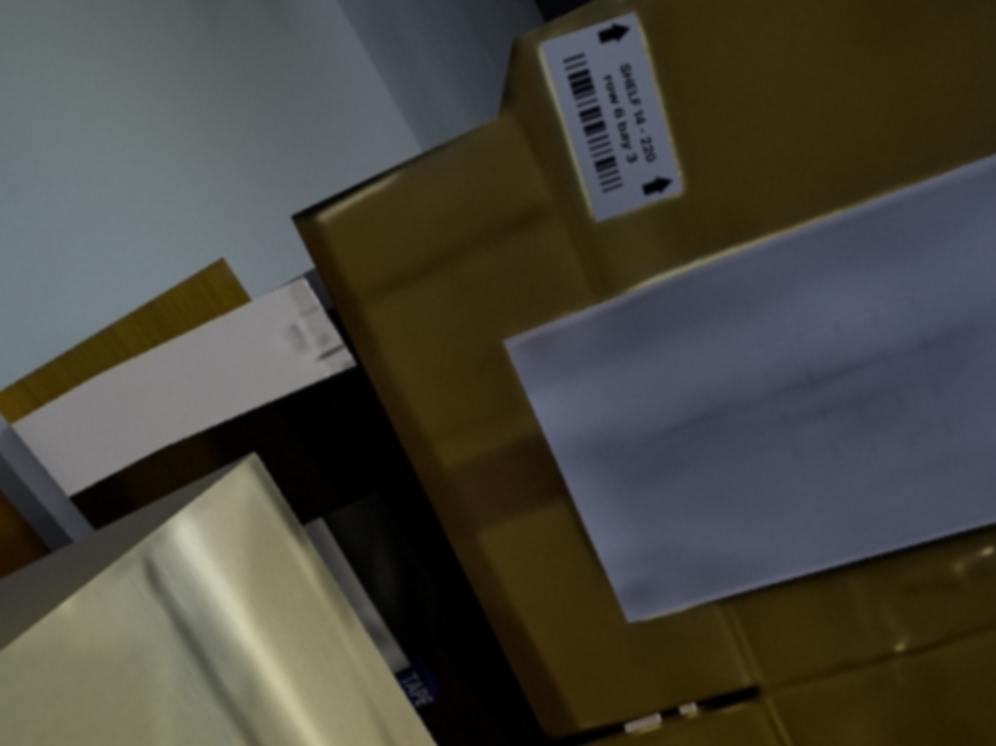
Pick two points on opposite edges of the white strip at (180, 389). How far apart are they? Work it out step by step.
Actual span ≈ 6.2 cm
Opposite edges: (160, 345), (200, 431)
Apparent span = sqrt((200 - 160)^2 + (431 - 345)^2) = 95 px
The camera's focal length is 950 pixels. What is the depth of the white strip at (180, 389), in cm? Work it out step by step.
Distance = focal length * actual span / apparent span = 950 * 6.2 / 95 = 62.0 cm
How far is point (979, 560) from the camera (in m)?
0.566
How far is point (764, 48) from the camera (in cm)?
45.9
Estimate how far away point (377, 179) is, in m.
0.512
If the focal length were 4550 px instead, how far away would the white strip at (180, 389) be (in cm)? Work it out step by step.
Distance = focal length * actual span / apparent span = 4550 * 6.2 / 95 = 296.9 cm
